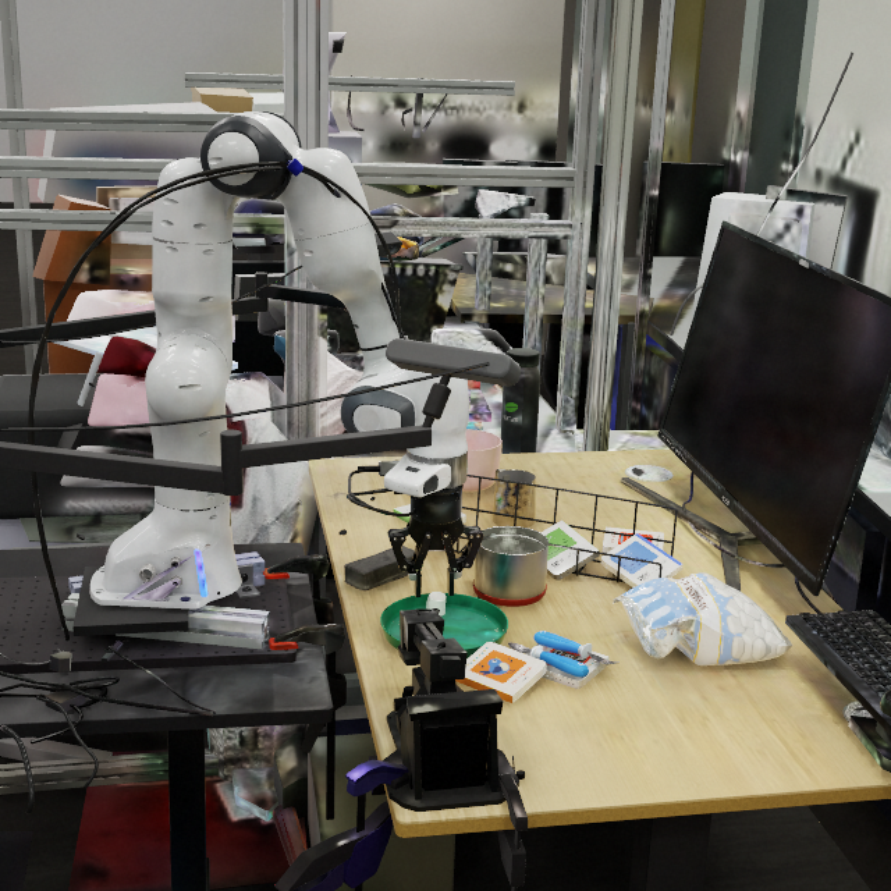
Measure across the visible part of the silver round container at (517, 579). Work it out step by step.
Actual span ≈ 11.0 cm
Edge pixels: (474, 565), (546, 567)
Span in pixels = √((546 - 474)² + (567 - 565)²) = 72 px
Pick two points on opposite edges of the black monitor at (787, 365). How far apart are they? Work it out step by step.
Actual span ≈ 50.8 cm
Edge pixels: (718, 541), (826, 267)
Span in pixels = √((826 - 718)² + (541 - 267)²) = 295 px
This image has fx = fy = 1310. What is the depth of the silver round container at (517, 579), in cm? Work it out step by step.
Depth = focal length × actual span / span in pixels = 1310 × 11.0 / 72 = 200.1 cm
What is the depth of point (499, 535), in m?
2.061
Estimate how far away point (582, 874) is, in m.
2.582
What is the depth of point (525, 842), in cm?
267.5
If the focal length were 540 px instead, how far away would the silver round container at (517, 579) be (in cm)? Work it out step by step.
Depth = focal length × actual span / span in pixels = 540 × 11.0 / 72 = 82.5 cm
